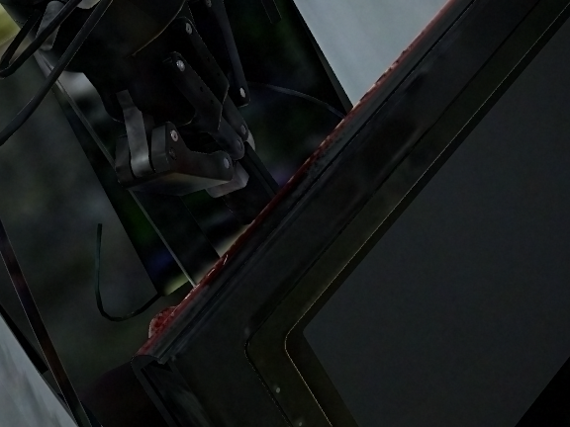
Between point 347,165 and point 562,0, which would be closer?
point 347,165

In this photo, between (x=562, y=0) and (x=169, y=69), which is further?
(x=562, y=0)

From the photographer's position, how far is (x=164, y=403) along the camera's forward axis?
3.752 ft

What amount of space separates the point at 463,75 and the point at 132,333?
190.2 centimetres

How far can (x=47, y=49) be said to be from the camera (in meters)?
1.098

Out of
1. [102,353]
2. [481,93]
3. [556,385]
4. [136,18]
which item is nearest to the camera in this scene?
[136,18]

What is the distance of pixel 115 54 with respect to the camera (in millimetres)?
1130

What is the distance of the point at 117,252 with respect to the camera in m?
3.202

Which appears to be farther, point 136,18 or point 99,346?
point 99,346

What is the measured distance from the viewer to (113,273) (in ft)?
10.417

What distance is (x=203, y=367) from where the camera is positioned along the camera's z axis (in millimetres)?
1117

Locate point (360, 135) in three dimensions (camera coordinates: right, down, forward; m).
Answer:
(0.033, -0.034, 1.164)

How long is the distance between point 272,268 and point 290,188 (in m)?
0.041

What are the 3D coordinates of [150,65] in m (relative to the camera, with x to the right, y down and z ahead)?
(-0.058, -0.065, 1.151)

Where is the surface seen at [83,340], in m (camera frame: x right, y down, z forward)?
(-0.237, 0.150, 3.105)

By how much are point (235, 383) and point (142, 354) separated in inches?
1.74

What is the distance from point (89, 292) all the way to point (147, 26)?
2057 millimetres

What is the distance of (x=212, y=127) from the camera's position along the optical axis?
1181 mm

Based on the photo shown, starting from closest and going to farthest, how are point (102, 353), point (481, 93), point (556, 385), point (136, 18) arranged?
point (136, 18)
point (481, 93)
point (556, 385)
point (102, 353)

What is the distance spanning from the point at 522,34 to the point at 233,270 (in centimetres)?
19.4

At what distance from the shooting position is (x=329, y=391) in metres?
1.198

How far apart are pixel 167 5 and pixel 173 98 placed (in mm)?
48

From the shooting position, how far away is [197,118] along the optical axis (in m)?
1.181
